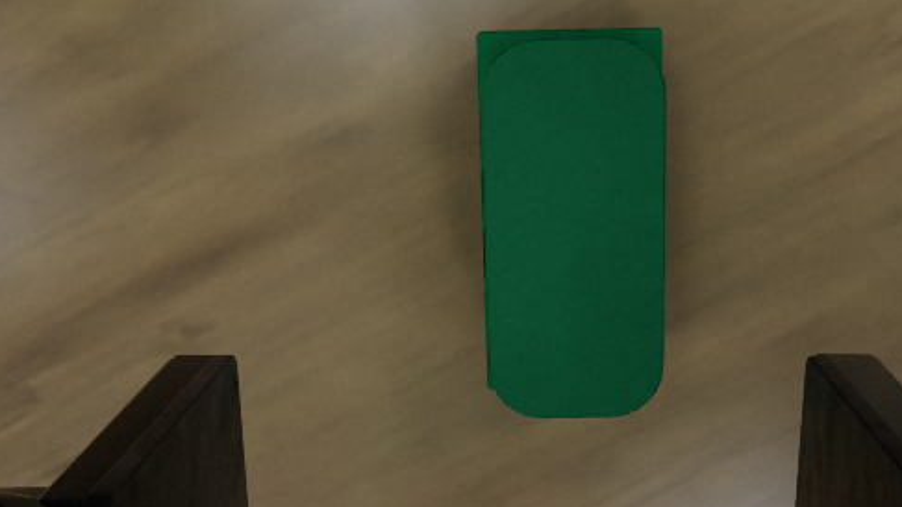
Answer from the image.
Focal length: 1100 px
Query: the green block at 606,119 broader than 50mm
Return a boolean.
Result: false
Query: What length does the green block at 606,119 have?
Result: 61mm
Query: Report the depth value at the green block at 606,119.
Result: 167mm
